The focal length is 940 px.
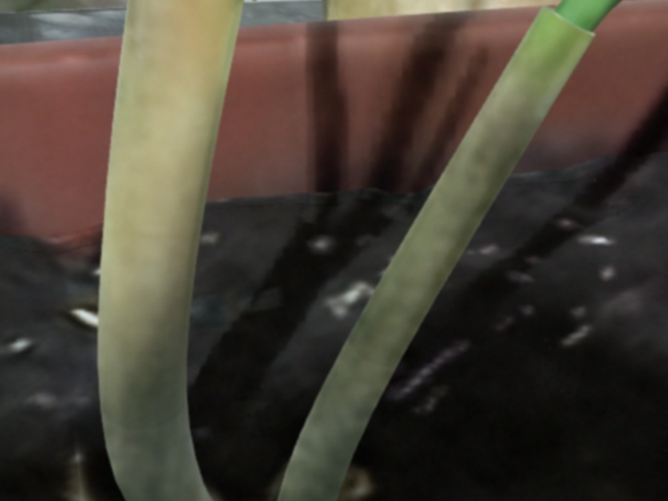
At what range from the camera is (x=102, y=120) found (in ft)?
0.53

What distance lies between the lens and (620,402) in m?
0.13

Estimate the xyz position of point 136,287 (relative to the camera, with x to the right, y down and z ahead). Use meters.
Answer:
(-0.019, 0.004, 0.090)

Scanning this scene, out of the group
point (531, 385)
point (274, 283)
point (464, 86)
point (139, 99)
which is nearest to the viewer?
point (139, 99)

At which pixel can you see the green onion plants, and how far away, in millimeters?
(164, 68), 80 millimeters

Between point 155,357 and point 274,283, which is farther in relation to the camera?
point 274,283

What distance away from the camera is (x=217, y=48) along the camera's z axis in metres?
0.08

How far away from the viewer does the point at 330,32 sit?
16.8 centimetres

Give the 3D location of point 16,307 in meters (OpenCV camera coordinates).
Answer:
(-0.050, 0.009, 0.148)

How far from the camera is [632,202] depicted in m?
0.18

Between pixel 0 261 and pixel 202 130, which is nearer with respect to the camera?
pixel 202 130

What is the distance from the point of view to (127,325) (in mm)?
93

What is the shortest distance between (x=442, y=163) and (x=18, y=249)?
0.263 feet

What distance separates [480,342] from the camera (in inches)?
5.60

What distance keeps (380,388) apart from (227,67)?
0.137 ft

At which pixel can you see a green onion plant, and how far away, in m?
[544, 72], 0.089 m

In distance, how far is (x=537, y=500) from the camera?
119mm
